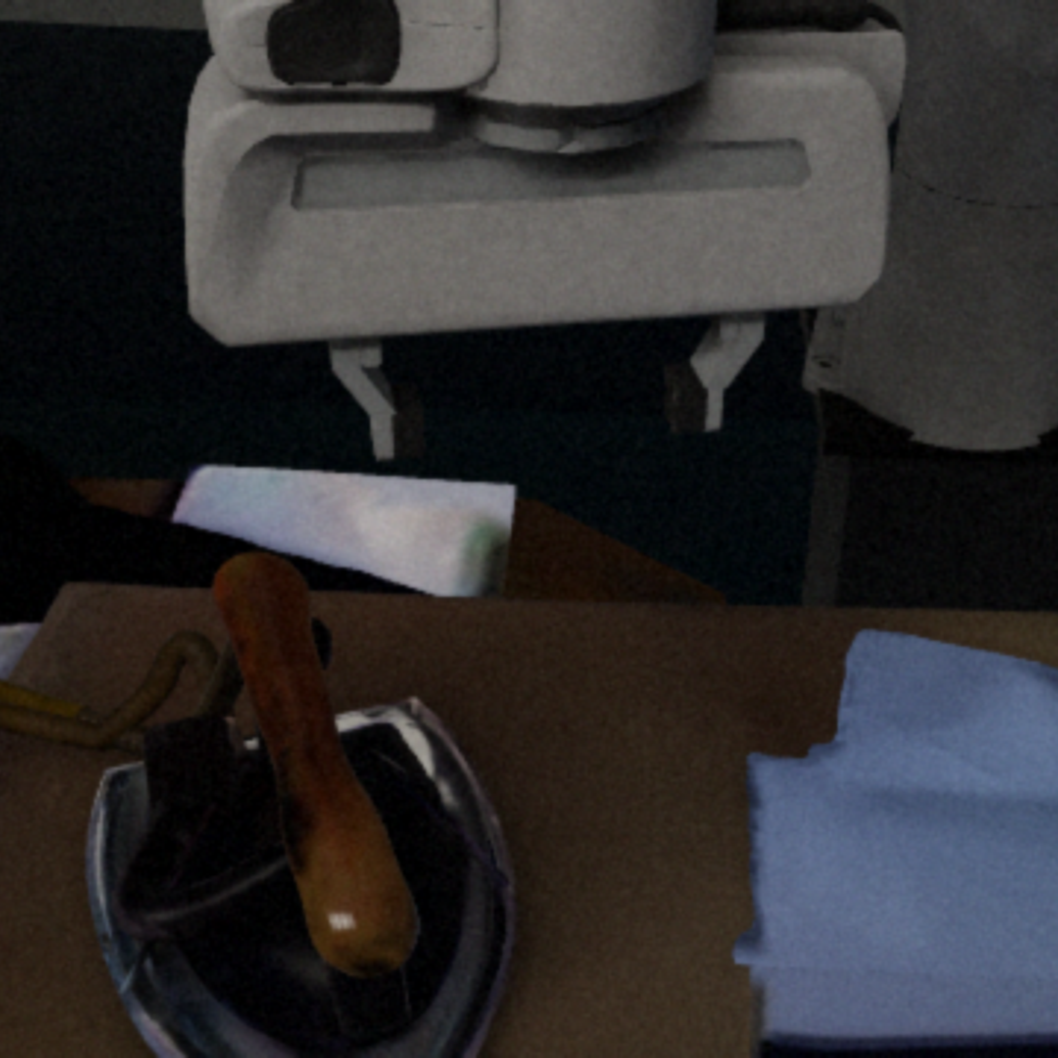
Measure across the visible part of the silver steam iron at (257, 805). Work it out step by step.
Actual span ≈ 15.6 cm
Endpoints: (94, 805), (493, 805)
Span in the image = 493 - 94 = 399 px
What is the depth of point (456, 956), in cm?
56.7
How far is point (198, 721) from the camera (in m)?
0.59
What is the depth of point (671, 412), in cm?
51.1
